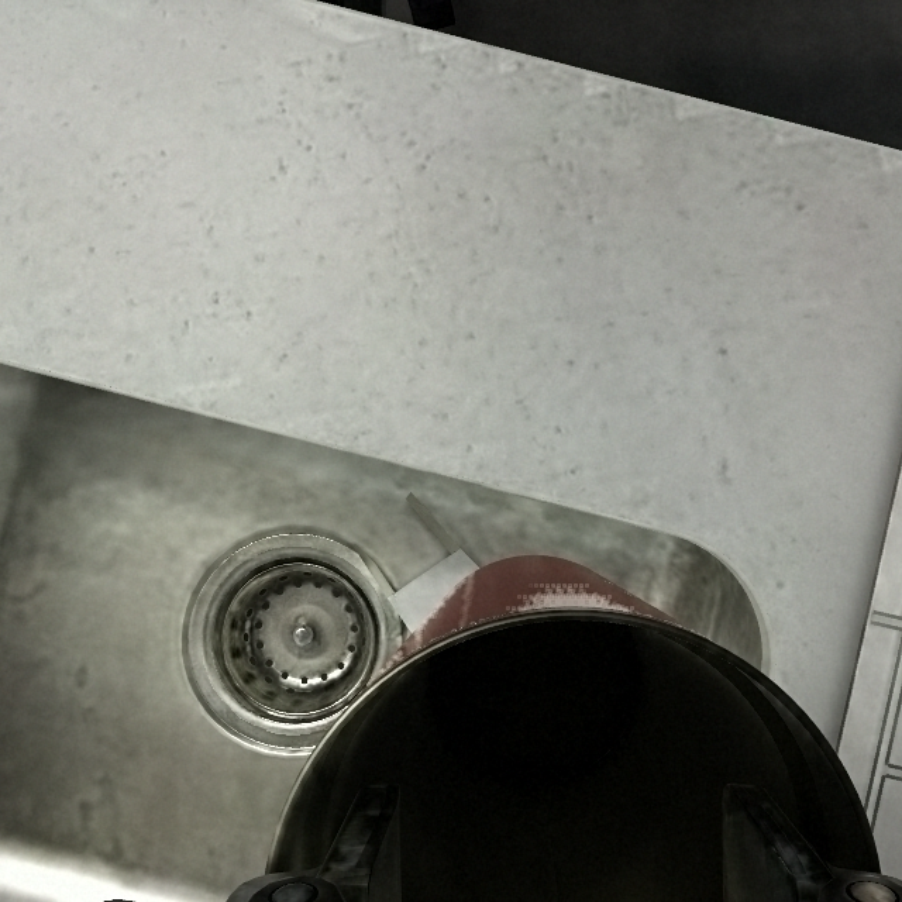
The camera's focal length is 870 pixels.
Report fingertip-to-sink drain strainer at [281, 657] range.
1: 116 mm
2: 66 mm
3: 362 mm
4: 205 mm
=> 3
